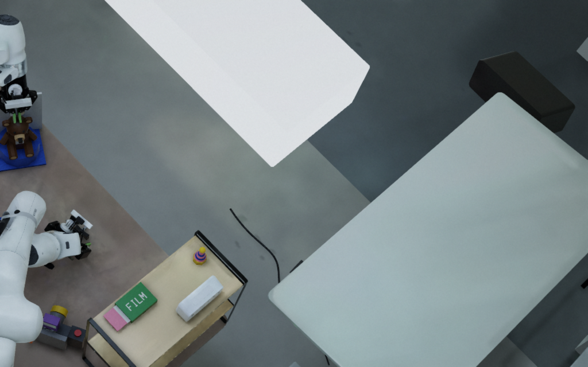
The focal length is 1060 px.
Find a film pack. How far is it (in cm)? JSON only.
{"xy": [131, 304], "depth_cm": 287.0}
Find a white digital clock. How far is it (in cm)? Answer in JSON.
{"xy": [186, 313], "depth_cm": 284.9}
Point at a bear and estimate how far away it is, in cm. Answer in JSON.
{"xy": [15, 132], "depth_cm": 322.6}
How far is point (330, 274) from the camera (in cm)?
344.9
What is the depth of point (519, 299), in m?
3.554
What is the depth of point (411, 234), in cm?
357.6
